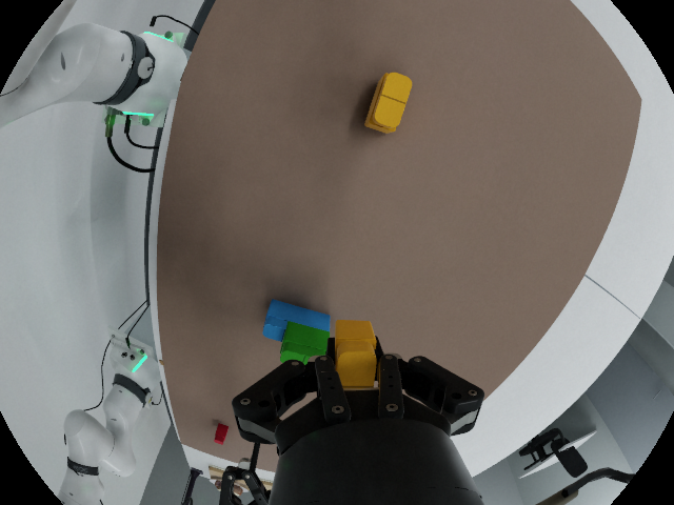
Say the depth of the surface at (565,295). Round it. 39 cm.
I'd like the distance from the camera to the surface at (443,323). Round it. 40 cm.
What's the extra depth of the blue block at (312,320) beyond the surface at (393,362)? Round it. 21 cm.
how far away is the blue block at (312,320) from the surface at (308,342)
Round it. 5 cm.
